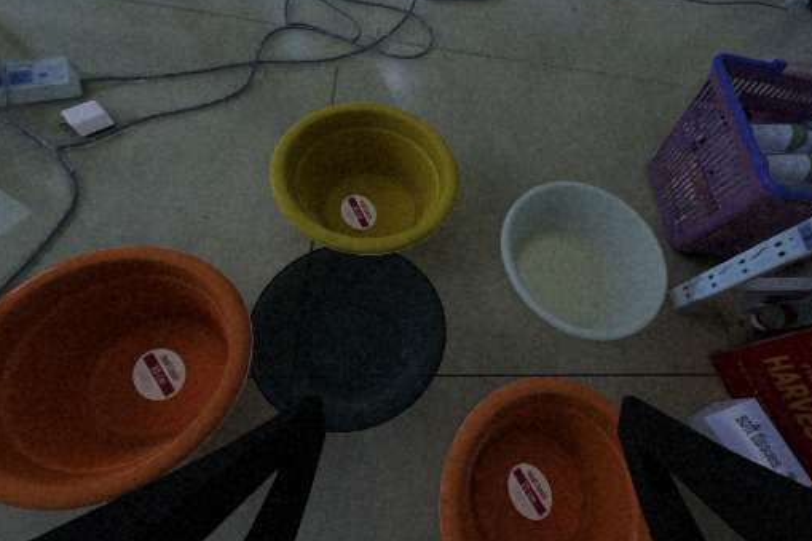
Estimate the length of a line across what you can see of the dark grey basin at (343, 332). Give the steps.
True span ~ 25.1 cm
Edges: (253, 337), (444, 343)
Span in pixels = sqrt((444 - 253)**2 + (343 - 337)**2) = 191 px
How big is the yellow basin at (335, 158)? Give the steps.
True span ~ 29.5 cm
Edges: (270, 178), (459, 178)
Span in pixels = 459 - 270 = 189 px
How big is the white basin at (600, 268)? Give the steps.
True span ~ 29.0 cm
Edges: (520, 197), (647, 325)
Span in pixels = sqrt((647 - 520)**2 + (325 - 197)**2) = 180 px
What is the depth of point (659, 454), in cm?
8.6
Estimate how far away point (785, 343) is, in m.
0.567
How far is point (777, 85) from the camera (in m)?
0.722
